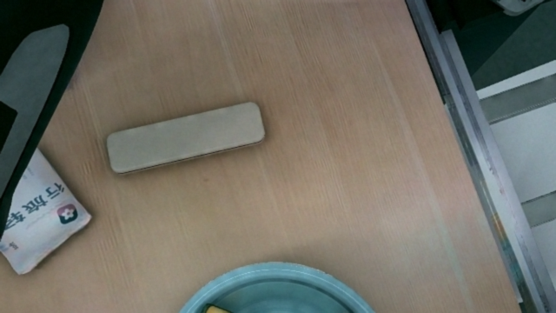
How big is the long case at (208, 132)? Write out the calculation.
Real span ≈ 17.1 cm
Endpoints: (108, 155), (262, 120)
Span in the image = √((262 − 108)² + (155 − 120)²) = 158 px
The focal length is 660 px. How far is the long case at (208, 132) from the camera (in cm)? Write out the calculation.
Depth = focal length × real span / span in the image = 660 × 17.1 / 158 = 71.4 cm
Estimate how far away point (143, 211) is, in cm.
72.7
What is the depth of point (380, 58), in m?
0.757
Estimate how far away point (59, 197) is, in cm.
71.1
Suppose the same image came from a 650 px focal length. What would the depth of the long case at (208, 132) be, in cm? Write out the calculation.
Depth = focal length × real span / span in the image = 650 × 17.1 / 158 = 70.3 cm
